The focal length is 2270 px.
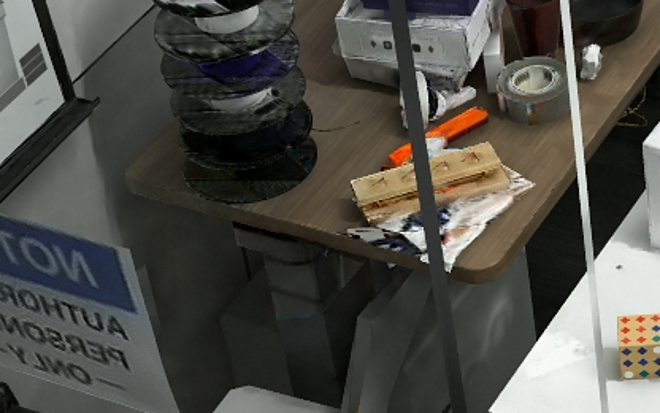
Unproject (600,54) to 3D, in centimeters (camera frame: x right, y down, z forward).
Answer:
(41.6, -23.3, 348.9)

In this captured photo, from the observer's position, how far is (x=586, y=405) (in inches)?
111.10

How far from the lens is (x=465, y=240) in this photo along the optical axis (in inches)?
126.71

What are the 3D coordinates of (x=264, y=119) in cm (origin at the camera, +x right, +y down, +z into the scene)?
(-9.5, -12.5, 329.2)

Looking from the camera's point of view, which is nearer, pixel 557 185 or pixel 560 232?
pixel 557 185

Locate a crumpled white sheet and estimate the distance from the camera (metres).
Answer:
[467, 220], 3.254 metres

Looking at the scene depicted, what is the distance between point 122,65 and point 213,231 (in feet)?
1.406

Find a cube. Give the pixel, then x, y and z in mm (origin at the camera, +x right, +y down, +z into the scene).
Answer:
(638, 337), at (383, 162, 2818)

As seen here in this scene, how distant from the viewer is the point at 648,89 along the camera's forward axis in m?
4.703

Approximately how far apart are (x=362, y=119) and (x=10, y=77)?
23.18 inches

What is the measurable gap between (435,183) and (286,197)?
234 millimetres

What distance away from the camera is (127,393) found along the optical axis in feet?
6.656

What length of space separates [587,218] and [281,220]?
1.581m

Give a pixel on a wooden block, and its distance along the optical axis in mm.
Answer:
(478, 165), 3281 mm

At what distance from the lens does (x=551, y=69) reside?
343.7 centimetres

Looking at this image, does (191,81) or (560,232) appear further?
(560,232)

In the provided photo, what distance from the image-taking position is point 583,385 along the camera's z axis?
9.355 feet

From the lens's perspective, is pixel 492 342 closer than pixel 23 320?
No

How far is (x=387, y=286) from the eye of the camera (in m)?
3.525

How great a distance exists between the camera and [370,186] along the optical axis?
10.761 feet
